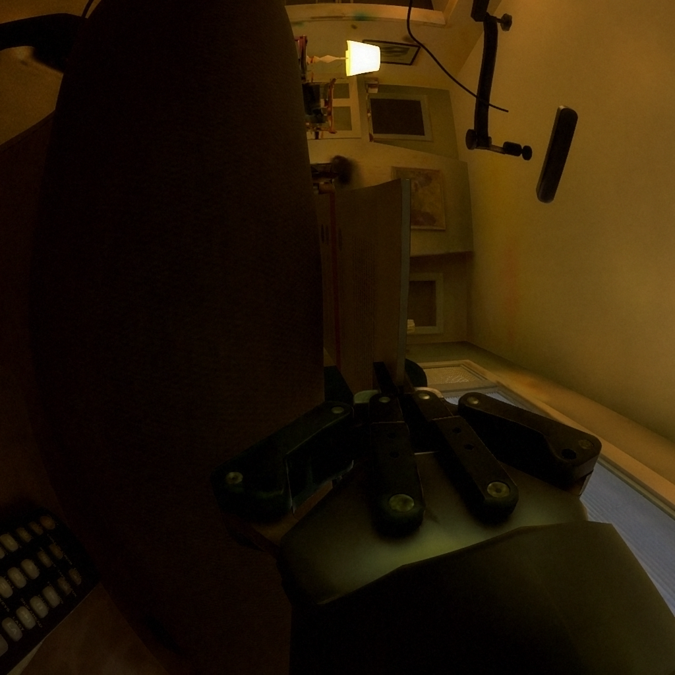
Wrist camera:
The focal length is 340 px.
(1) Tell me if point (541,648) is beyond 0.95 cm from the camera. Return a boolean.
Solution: True
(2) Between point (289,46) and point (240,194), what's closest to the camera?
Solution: point (240,194)
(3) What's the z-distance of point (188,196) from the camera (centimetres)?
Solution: 12.7
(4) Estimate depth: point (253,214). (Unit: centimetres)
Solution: 15.0
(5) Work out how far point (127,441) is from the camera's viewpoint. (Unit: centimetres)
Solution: 13.6
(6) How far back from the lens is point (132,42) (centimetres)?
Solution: 10.4
